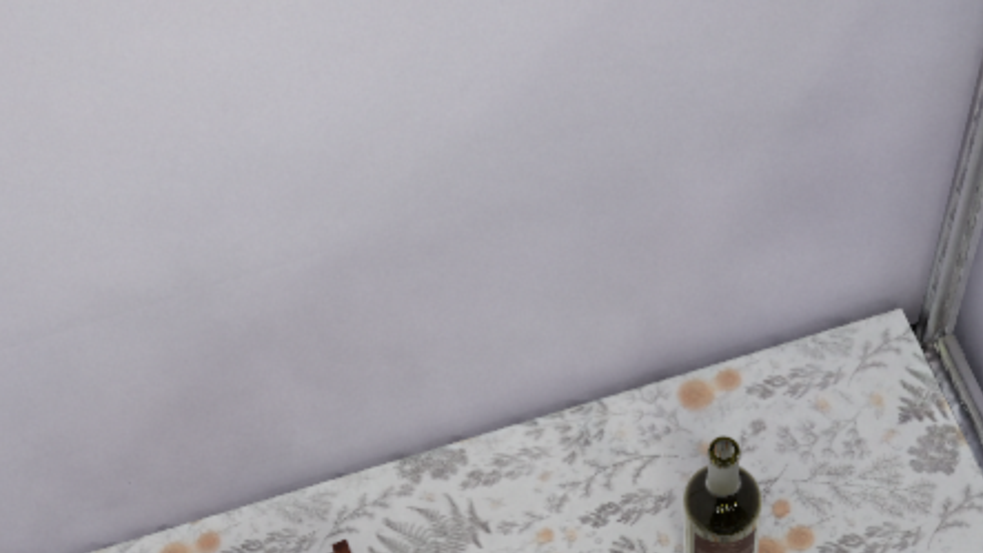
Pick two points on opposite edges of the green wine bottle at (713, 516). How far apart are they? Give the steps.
True size ≈ 7.2 cm
Edge pixels: (683, 516), (760, 516)
Size in the image = 760 - 683 = 77 px
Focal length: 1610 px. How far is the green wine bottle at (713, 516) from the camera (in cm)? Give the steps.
Distance = focal length × true size / size in the image = 1610 × 7.2 / 77 = 150.5 cm
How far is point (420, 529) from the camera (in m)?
1.780
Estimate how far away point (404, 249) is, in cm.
150.0
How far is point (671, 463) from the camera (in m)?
1.768
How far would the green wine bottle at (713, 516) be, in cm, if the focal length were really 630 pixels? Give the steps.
Distance = focal length × true size / size in the image = 630 × 7.2 / 77 = 58.9 cm
